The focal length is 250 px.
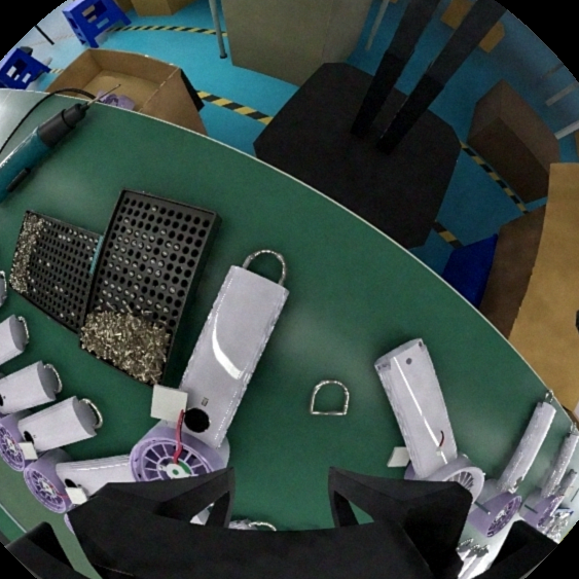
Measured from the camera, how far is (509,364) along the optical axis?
0.608ft

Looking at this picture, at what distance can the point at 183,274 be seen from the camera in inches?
6.37

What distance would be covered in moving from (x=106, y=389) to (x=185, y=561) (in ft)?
0.689

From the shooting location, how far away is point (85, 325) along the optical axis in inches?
5.98

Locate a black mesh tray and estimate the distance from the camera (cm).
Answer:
(131, 270), 16.1 cm

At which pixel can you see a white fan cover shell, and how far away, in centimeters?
(413, 376), 15.3 centimeters

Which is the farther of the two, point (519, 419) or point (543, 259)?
point (543, 259)

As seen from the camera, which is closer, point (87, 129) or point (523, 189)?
point (87, 129)

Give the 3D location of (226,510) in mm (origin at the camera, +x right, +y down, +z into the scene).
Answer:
(-26, 93, 76)

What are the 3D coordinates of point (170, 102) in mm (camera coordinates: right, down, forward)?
(-278, -453, 448)

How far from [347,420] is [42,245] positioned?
314 millimetres

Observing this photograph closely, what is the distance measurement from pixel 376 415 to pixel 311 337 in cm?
8.7

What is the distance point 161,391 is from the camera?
4.91 inches

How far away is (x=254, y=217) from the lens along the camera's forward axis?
0.176 meters

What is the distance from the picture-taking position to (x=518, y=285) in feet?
1.802

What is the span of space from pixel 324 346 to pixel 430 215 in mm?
726

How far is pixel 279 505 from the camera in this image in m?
0.176

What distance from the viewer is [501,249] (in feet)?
2.298

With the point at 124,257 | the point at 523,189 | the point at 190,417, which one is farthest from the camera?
the point at 523,189
